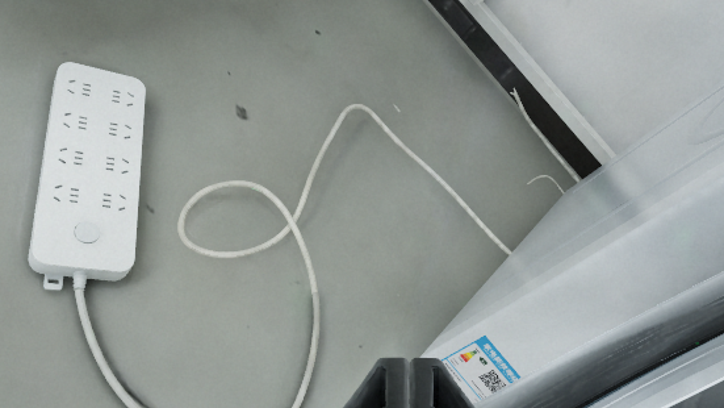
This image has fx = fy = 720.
Find the depth of the white power strip at 95,177. (in centimeters) 72.5 cm.
What's the length of the vector from point 277,140 to the white power strip at 95,177, in centimeters? 23.9 cm.
Between point 492,344 and the white power cable at 107,375, how far is it, in centimeters? 35.9 cm.
What is the range offset of point 359,124 behind point 492,344, in centimeters? 26.6 cm.
how far is it point 326,379 to point 401,275
(in centimeters) 17.6 cm.
Depth check: is point 234,167 in front of the white power cable at 107,375 from the camera's point of view? Reply YES or NO. NO.
Estimate the distance that separates point 359,124 and point 287,82. (in centimeters) 11.2 cm.
Could you estimate how far point 277,140 is from the camera, in centimeters? 89.9 cm.
